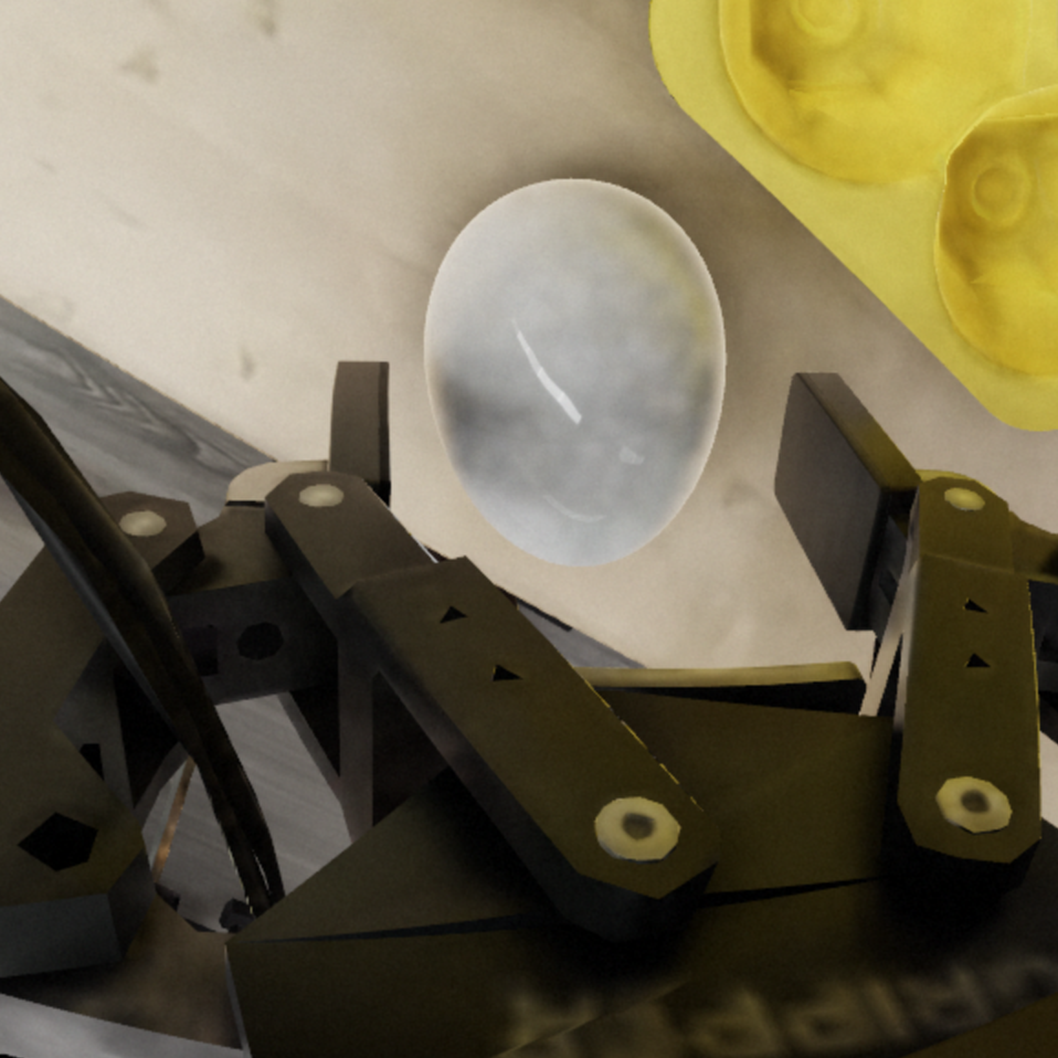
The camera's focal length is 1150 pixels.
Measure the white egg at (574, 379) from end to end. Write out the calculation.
Physical size ≈ 5.7 cm
Edges: (574, 179), (574, 566)
Size in the image = 566 − 179 = 387 px
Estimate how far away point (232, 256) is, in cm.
18.8
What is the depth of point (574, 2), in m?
0.172
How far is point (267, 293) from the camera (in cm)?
19.1
